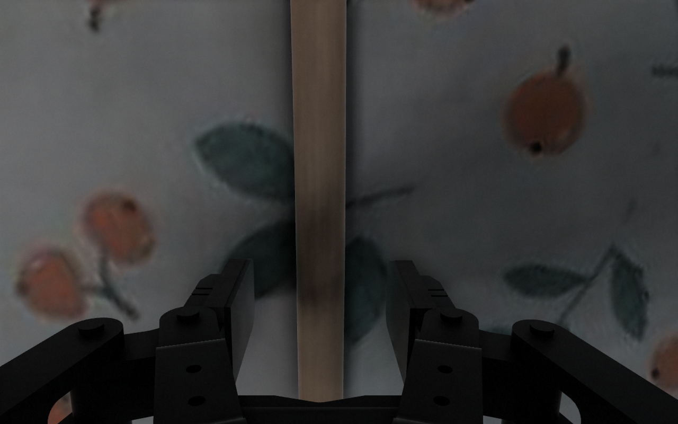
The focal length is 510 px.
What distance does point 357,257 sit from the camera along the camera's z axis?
17.0 cm

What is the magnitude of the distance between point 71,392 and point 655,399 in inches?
4.33

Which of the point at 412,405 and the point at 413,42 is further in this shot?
the point at 413,42

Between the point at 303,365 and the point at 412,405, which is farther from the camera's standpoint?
the point at 303,365

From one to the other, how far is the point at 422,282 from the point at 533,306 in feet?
0.197

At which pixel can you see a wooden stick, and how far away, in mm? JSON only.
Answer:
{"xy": [320, 120], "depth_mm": 143}

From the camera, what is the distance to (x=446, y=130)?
0.161m

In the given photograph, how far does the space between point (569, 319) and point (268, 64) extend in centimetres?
13.2

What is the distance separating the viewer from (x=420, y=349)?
9.2 cm

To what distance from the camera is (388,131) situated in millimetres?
160

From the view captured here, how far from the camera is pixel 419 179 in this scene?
0.540 ft

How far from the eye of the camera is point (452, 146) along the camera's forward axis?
16.2 cm

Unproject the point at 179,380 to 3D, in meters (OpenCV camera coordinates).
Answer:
(-0.025, 0.027, 0.081)

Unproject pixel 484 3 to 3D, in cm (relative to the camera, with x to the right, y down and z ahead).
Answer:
(4.3, -6.1, 15.2)

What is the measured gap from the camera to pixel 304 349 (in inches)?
6.44

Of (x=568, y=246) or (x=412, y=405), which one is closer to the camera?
(x=412, y=405)

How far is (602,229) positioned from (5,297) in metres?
0.199

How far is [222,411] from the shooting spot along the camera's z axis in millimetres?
74
